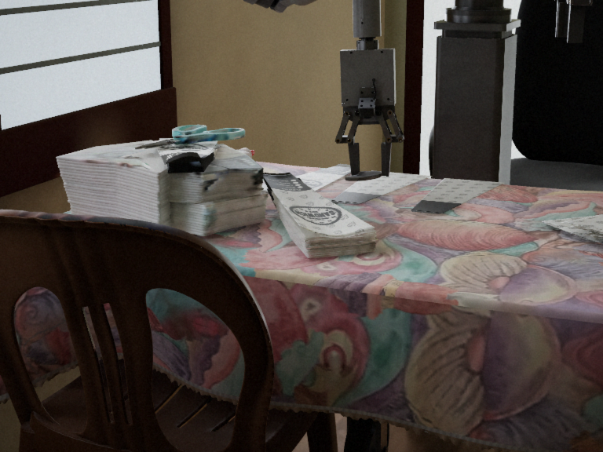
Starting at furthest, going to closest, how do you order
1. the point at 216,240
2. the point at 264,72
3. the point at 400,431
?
the point at 264,72 > the point at 400,431 > the point at 216,240

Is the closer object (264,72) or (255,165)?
(255,165)

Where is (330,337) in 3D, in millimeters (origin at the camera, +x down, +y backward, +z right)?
(147, -1403, 38)

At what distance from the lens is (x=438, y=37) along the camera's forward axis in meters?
2.14

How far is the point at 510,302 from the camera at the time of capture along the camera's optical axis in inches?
51.21

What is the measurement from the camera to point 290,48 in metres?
3.42

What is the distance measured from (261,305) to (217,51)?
1643 millimetres

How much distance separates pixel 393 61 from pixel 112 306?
0.69 meters

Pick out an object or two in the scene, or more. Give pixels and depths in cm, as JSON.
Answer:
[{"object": "teal scissors", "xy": [178, 133], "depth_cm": 177.8}, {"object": "white paper pack", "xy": [463, 191], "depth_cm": 186.8}]

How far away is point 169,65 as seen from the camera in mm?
2706

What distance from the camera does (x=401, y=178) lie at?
197.6 centimetres

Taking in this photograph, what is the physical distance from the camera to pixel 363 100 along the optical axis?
1.77 m

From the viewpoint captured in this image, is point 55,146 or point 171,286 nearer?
point 171,286

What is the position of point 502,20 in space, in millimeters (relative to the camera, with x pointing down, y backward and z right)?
(-410, -2113, 401)

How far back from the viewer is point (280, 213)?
160.8 centimetres

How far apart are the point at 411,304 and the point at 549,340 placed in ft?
0.58

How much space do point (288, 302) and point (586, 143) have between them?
1813 mm

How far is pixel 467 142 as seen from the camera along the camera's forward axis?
216.4 cm
